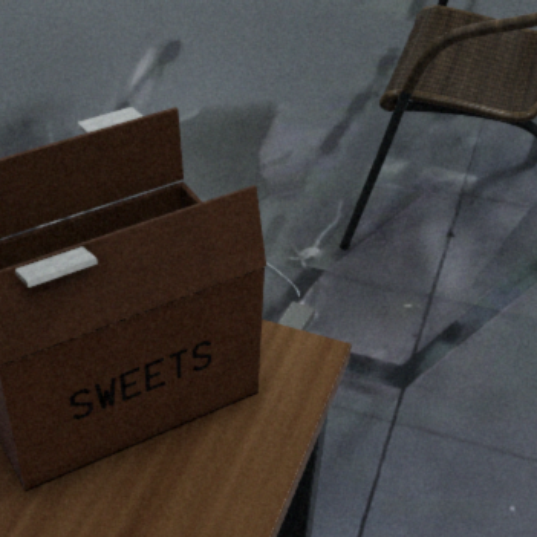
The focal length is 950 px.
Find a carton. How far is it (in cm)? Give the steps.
Location: (172, 315)
Endpoints: (58, 140), (168, 431)
Size in the image = √((168 − 58)² + (431 − 140)²) = 311 px
True size ≈ 20.4 cm
Depth = focal length × true size ÷ size in the image = 950 × 20.4 ÷ 311 = 62.3 cm
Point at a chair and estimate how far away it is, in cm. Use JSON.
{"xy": [449, 55], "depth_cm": 207.9}
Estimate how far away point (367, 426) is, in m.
1.827
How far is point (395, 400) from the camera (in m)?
1.875
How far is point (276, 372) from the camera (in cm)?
68.7
